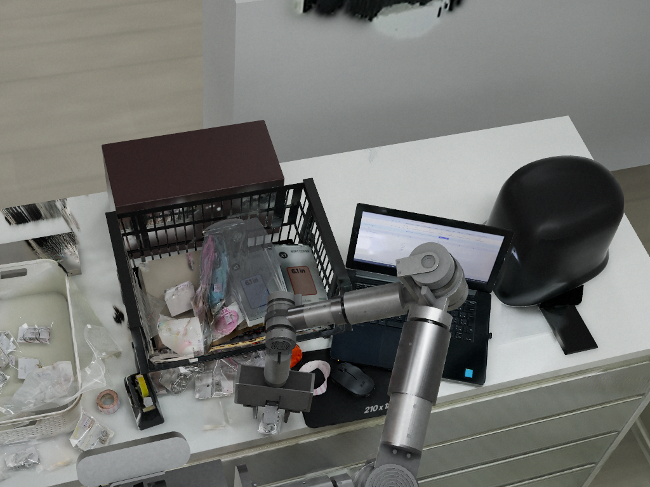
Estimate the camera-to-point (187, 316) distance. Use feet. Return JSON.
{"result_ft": 7}
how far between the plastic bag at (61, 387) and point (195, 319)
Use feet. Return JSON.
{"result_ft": 1}
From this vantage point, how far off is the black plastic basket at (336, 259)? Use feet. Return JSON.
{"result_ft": 7}
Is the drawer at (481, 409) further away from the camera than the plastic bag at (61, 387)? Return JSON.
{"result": true}
